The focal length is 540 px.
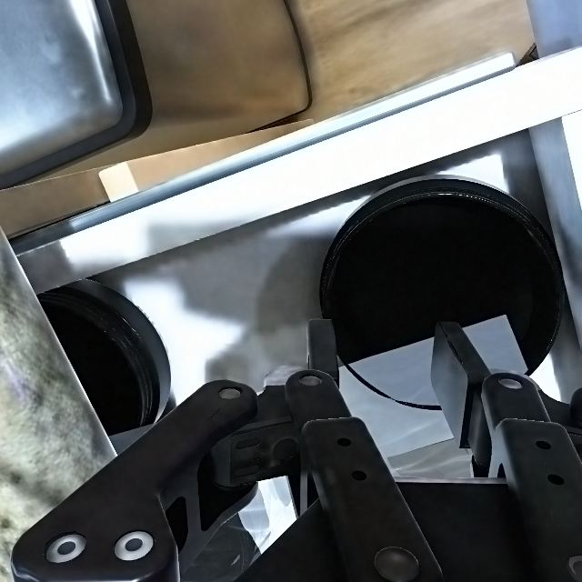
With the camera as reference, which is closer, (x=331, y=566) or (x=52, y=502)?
(x=331, y=566)

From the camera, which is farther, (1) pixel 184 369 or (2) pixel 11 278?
(1) pixel 184 369

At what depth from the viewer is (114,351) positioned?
276 mm

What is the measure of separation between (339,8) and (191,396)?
0.885 metres

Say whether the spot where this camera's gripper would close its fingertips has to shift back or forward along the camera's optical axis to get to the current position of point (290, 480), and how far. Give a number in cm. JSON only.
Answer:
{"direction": "back", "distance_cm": 4.6}

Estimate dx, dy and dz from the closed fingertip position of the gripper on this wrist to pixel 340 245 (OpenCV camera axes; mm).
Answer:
(-9, -36, 36)

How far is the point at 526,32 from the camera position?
81.6cm

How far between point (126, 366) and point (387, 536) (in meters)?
0.225

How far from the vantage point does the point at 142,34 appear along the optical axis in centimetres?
34.9

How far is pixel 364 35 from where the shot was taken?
2.835ft

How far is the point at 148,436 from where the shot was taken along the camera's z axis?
0.341 feet

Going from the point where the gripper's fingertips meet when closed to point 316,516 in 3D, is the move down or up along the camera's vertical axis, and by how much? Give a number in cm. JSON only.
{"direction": "down", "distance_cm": 1.9}

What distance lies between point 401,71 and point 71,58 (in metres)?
0.671

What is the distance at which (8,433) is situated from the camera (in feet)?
0.490

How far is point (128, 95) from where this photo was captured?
0.324m

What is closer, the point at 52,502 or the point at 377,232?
the point at 52,502

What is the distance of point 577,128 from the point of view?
15.7 cm

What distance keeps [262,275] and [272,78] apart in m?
0.492

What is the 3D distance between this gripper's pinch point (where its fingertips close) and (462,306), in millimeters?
76

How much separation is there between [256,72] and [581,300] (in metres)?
0.495

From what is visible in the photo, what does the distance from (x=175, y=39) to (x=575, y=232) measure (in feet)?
1.082

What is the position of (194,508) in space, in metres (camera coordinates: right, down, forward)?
(-0.019, 0.043, 0.105)

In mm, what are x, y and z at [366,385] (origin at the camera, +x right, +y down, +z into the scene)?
(32, 40, 225)

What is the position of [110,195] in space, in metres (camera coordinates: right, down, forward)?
(-0.099, -0.053, 0.295)

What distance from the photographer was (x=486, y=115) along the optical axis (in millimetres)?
161

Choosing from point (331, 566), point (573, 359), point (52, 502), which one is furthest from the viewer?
point (573, 359)

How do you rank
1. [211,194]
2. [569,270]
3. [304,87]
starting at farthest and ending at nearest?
[304,87] → [569,270] → [211,194]
